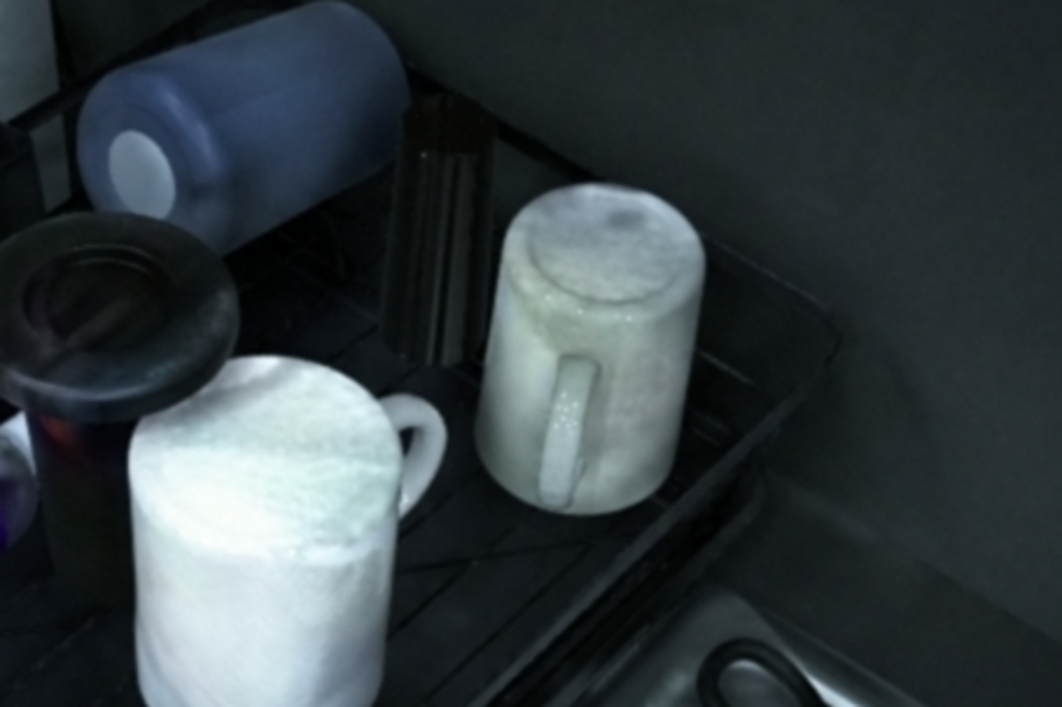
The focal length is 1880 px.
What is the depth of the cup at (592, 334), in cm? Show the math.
True size ≈ 12.2 cm
Edge pixels: (564, 512), (616, 184)
Size in the image = sqrt((616 - 564)^2 + (512 - 184)^2) = 332 px
Depth = focal length * true size / size in the image = 1880 * 12.2 / 332 = 69.1 cm
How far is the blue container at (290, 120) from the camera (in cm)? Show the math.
True size ≈ 13.6 cm
Edge pixels: (86, 190), (407, 81)
Size in the image = sqrt((407 - 86)^2 + (190 - 81)^2) = 339 px
Depth = focal length * true size / size in the image = 1880 * 13.6 / 339 = 75.4 cm
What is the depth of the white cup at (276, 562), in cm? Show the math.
True size ≈ 8.8 cm
Edge pixels: (133, 523), (391, 594)
Size in the image = sqrt((391 - 133)^2 + (594 - 523)^2) = 268 px
Depth = focal length * true size / size in the image = 1880 * 8.8 / 268 = 61.7 cm
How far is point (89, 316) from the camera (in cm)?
59.4
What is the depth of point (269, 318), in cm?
82.0
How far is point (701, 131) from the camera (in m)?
0.710
